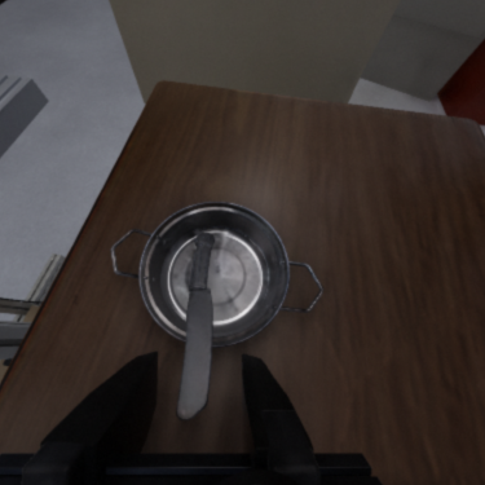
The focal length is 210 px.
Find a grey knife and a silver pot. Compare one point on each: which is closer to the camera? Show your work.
Grey knife: at (194, 342), depth ≈ 11.7 cm
Silver pot: at (241, 269), depth ≈ 16.7 cm
Comparison: 11.7 < 16.7
Closer to the camera: grey knife
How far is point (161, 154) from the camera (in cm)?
22.1
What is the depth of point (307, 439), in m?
0.05
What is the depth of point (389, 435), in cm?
12.8
